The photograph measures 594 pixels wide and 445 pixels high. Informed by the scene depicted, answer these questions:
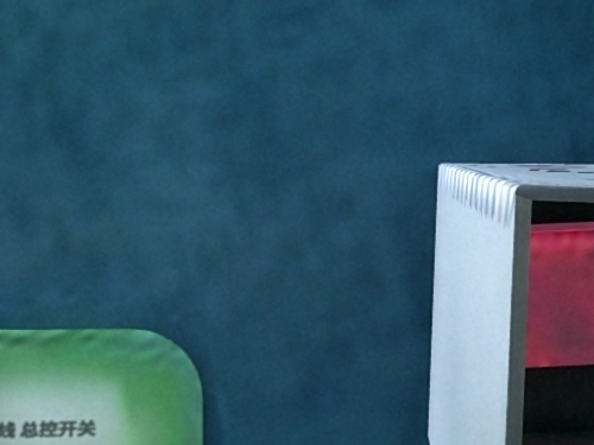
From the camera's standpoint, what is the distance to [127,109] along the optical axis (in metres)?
0.400

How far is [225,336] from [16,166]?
8.0cm

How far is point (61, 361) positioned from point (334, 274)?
3.34 inches

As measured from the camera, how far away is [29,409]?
40.5cm

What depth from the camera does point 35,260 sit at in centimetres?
40.4

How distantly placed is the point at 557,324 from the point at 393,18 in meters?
0.104

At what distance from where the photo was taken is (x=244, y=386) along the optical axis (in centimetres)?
40.4

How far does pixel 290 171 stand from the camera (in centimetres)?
39.9

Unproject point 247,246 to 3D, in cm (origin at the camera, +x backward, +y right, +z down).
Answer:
(-40.1, -1.5, 0.7)

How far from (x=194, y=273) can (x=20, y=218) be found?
0.054 metres

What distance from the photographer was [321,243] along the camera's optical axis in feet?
1.314

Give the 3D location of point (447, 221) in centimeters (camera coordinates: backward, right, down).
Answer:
(-34.7, 3.9, 0.0)

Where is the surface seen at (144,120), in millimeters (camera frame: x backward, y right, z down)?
(-400, -45, -30)

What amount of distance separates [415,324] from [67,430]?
108 millimetres

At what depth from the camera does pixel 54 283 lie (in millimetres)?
405

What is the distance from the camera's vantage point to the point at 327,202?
400 millimetres

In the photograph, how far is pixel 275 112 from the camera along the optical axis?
1.307 feet

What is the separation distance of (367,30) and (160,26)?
6.1 cm
